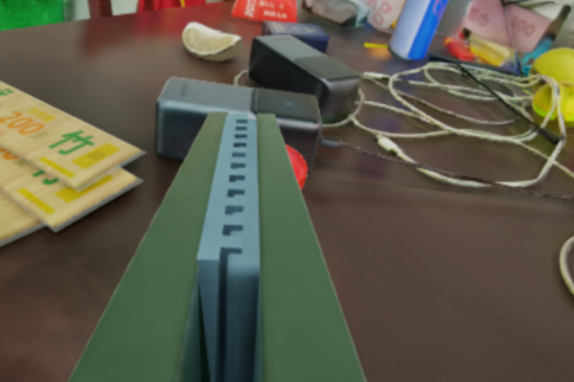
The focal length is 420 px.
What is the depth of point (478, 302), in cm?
25.3
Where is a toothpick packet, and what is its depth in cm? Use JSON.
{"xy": [17, 117], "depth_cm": 33.2}
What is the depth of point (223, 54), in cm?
51.9
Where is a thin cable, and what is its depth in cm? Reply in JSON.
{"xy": [324, 142], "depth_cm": 33.2}
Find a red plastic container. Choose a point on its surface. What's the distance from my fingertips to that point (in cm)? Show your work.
Where the fingertips would meet: at (240, 171), depth ≈ 8.4 cm
Red plastic container: at (267, 2), depth ≈ 69.4 cm
Forward = object depth - fingertip depth = 69.4 - 8.4 = 61.0 cm
Right of the fingertips ≈ 5.1 cm
Down from the fingertips ≈ -25.2 cm
Distance = √(forward² + right² + down²) = √(61.0² + 5.1² + (-25.2)²) = 66.2 cm
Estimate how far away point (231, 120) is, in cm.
7.6
